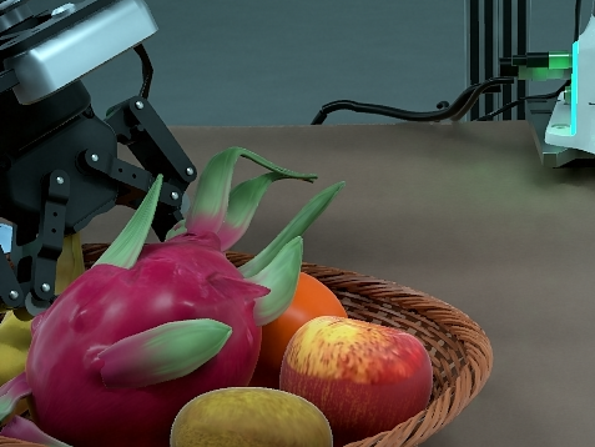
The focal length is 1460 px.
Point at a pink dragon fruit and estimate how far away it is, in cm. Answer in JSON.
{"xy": [171, 340], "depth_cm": 65.6}
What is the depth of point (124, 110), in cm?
82.3
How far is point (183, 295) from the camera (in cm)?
67.5
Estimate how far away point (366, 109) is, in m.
1.390
